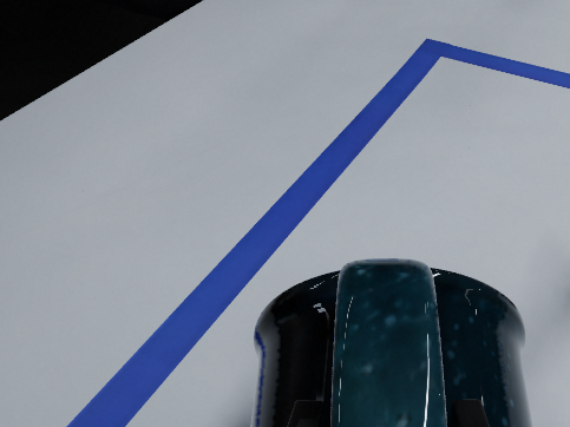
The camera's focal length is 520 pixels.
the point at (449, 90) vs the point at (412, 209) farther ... the point at (449, 90)
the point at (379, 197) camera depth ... 33.2 centimetres
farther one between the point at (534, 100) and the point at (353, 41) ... the point at (353, 41)
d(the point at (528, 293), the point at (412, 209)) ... 9.0 centimetres
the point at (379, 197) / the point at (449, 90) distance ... 14.0 centimetres
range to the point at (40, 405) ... 26.1 centimetres
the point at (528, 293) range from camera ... 26.1 centimetres
